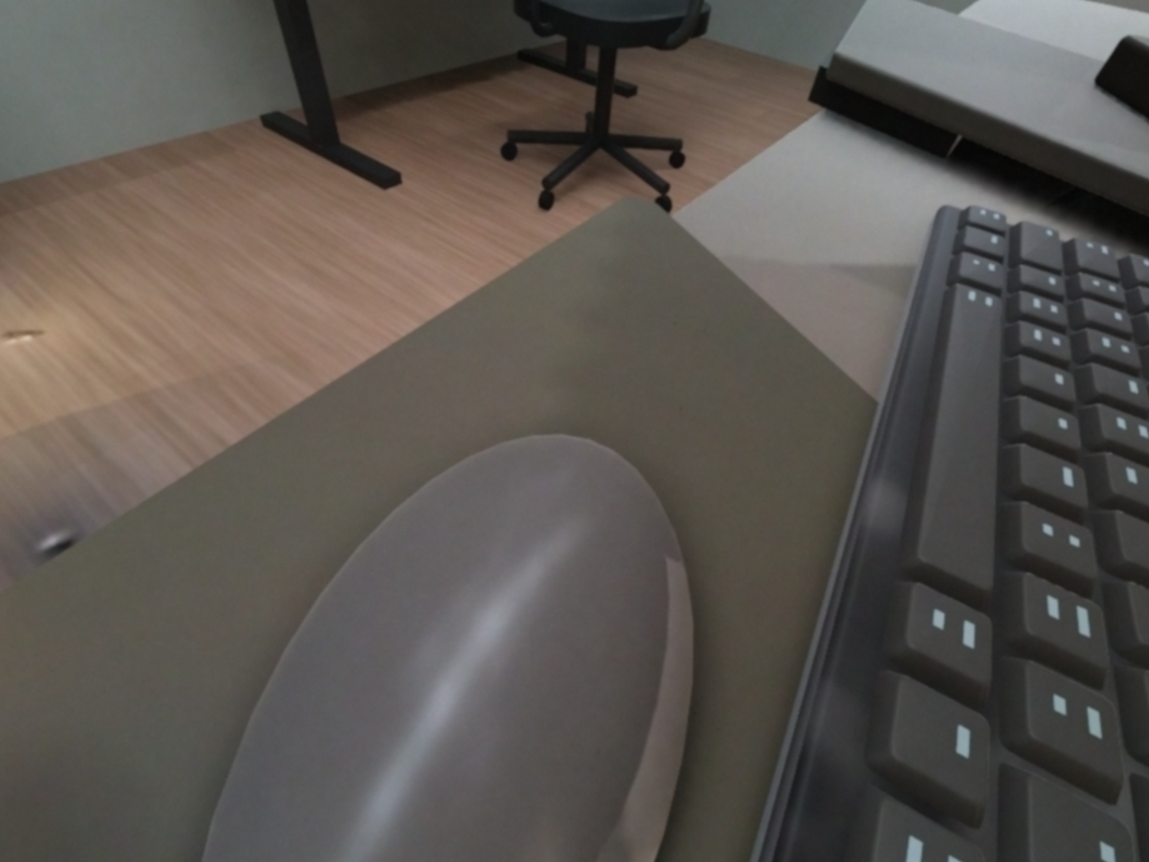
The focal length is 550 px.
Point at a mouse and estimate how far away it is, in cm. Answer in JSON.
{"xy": [424, 810], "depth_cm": 5.3}
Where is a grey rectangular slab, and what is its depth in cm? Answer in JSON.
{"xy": [903, 91], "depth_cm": 26.4}
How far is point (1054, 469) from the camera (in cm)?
12.2
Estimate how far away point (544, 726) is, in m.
0.059
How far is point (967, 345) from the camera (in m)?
0.150
